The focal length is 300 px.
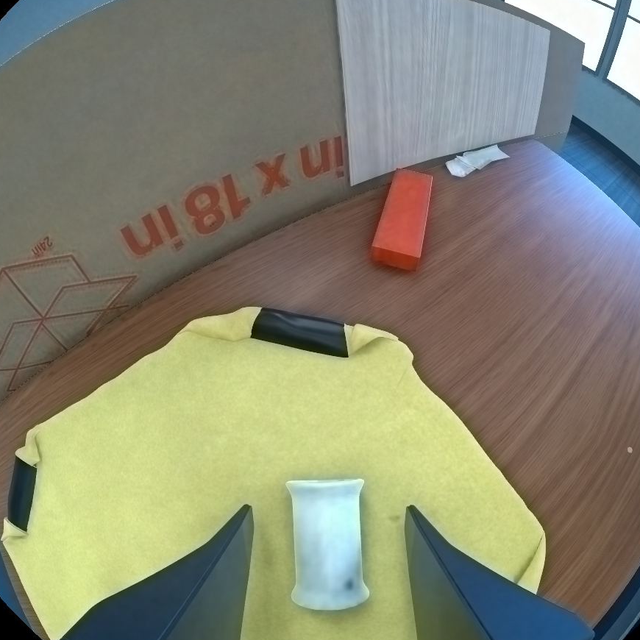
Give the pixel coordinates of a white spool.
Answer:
(327, 515)

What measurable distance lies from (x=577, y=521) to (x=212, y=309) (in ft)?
0.776

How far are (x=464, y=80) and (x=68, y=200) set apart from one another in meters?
0.291

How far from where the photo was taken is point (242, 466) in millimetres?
122

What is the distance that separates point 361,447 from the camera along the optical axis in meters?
0.124

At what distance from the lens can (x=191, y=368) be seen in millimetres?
146

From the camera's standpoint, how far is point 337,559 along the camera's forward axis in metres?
0.081

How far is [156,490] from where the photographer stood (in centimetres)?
11.5

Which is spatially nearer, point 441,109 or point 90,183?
point 90,183

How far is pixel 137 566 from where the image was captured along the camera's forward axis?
9.5cm

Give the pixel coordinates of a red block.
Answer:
(403, 230)

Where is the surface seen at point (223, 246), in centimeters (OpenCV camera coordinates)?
(-6.3, -4.7, 18.6)

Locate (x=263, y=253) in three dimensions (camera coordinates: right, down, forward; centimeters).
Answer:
(-3.5, -4.1, 18.3)

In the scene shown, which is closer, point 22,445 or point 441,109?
point 22,445

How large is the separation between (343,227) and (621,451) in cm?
23.4

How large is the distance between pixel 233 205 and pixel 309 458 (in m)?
0.146

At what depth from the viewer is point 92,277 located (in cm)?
14.5

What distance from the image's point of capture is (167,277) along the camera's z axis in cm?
17.7
